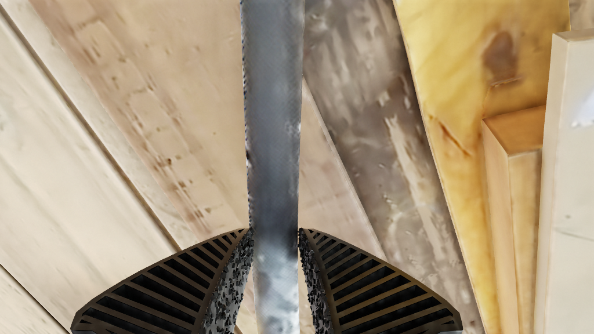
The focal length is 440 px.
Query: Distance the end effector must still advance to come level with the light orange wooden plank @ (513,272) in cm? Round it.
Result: approximately 3 cm
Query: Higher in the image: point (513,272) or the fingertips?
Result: the fingertips
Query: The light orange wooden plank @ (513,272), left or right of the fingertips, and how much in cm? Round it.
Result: 10 cm to the right
